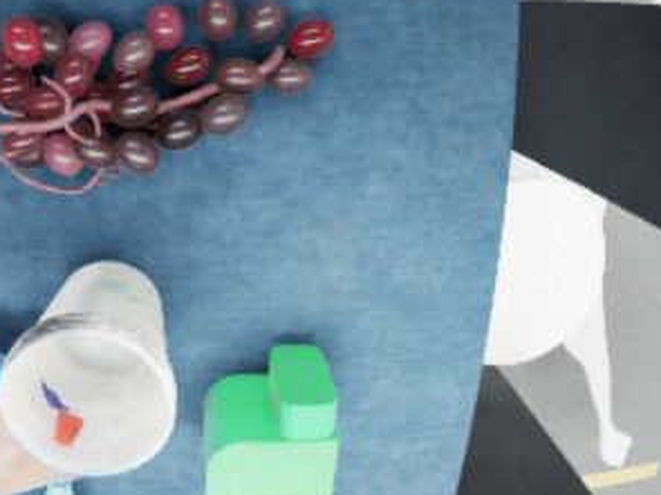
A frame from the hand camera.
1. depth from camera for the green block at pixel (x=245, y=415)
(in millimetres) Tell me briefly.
325 mm from the camera.
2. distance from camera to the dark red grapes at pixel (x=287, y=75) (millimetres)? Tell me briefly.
It's about 294 mm away.
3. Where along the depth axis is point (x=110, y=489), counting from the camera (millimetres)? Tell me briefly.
About 375 mm from the camera.
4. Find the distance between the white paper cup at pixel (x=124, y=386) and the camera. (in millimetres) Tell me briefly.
Depth: 314 mm.
